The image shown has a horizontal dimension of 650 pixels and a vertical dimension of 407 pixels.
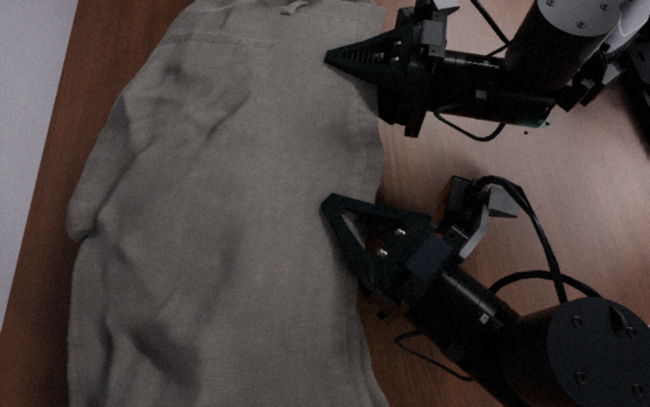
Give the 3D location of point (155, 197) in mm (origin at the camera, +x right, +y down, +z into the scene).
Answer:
(-138, -4, 328)

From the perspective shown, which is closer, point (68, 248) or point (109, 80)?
point (68, 248)

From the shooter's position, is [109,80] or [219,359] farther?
[109,80]

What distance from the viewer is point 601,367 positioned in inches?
7.59

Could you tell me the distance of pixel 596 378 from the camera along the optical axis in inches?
7.52

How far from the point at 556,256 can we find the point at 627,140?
0.20 meters

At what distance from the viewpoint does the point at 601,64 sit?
0.33 meters

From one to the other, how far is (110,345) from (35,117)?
0.993 feet

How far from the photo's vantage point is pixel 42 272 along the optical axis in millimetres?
415

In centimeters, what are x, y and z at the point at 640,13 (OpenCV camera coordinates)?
(25.0, -15.1, 32.0)

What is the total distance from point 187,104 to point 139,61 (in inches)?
9.17

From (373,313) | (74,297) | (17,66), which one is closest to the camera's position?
(74,297)

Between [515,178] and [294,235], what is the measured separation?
1.001 feet

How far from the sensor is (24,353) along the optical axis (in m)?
0.38

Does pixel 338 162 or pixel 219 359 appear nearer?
pixel 219 359

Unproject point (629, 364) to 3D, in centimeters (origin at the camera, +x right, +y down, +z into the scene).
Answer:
(14.6, 7.7, 19.4)

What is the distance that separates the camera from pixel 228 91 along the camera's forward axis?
14.29 inches

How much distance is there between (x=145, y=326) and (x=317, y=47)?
0.939ft

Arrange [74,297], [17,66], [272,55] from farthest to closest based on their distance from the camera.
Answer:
1. [17,66]
2. [272,55]
3. [74,297]

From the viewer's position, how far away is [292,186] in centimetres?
32.8

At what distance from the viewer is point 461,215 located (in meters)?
0.32

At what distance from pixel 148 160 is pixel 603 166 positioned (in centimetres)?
51.0

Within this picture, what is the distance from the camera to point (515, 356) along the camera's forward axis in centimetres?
22.7
